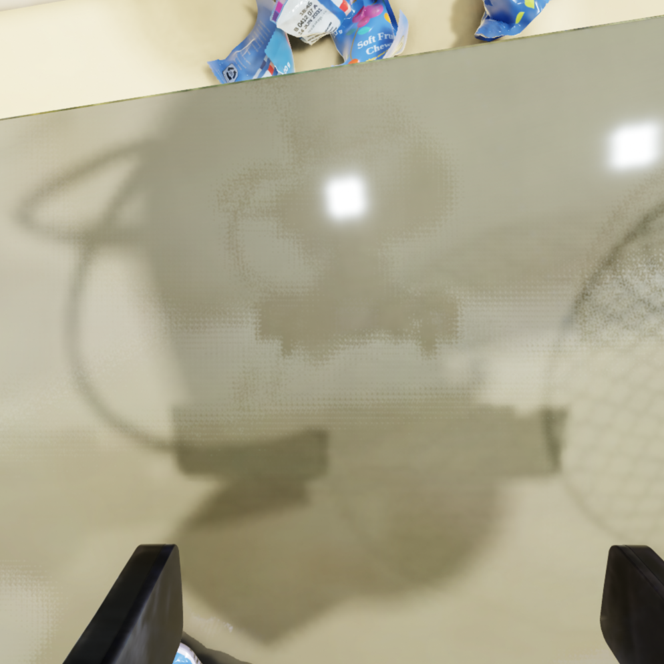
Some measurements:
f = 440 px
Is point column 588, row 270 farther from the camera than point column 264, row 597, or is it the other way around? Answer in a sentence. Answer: Between point column 588, row 270 and point column 264, row 597, the one lying at greater depth is point column 264, row 597.
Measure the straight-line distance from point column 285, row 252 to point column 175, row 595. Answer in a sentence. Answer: The actual distance between point column 285, row 252 and point column 175, row 595 is close to 12 centimetres.
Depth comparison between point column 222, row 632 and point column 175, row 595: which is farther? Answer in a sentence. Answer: Between point column 222, row 632 and point column 175, row 595, the greater distance from the camera belongs to point column 222, row 632.
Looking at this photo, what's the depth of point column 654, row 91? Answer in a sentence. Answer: From the lens, point column 654, row 91 is about 15 centimetres away.
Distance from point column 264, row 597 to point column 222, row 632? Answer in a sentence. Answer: distance from point column 222, row 632 to point column 264, row 597 is roughly 3 centimetres
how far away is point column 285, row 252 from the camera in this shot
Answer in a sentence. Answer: From the viewpoint of this photo, point column 285, row 252 is 17 centimetres away.
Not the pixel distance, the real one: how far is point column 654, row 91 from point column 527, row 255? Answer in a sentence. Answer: As the crow flies, point column 654, row 91 to point column 527, row 255 is 7 centimetres.
